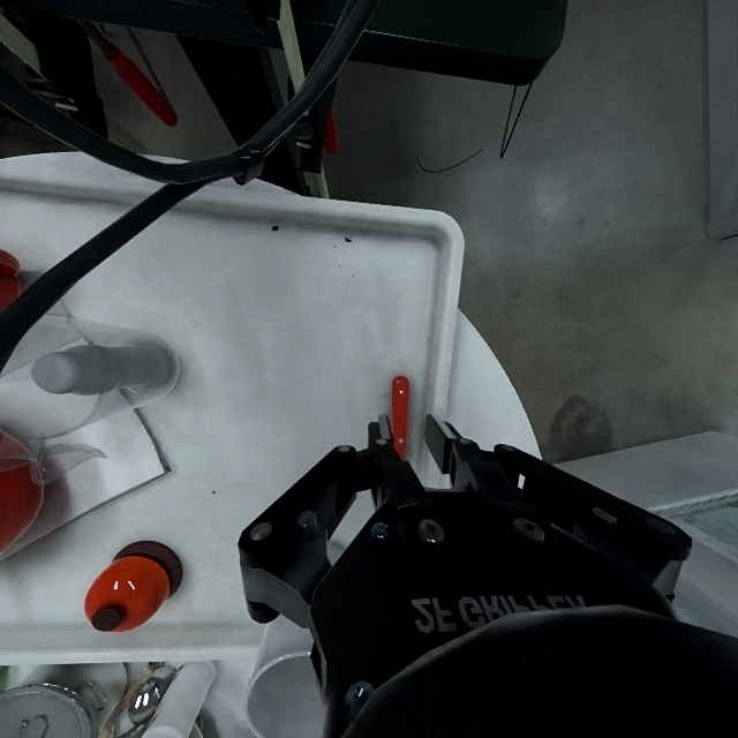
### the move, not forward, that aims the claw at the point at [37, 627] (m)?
0.361 left / 0.231 down

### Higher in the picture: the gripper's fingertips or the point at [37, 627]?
the gripper's fingertips

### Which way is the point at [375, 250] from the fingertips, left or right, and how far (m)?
0.017 left

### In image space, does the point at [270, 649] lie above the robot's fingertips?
no

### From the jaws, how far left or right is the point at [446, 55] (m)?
0.032 right

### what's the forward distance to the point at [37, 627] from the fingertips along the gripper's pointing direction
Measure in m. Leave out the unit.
0.040

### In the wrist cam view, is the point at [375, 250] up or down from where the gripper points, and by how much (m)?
0.140 up

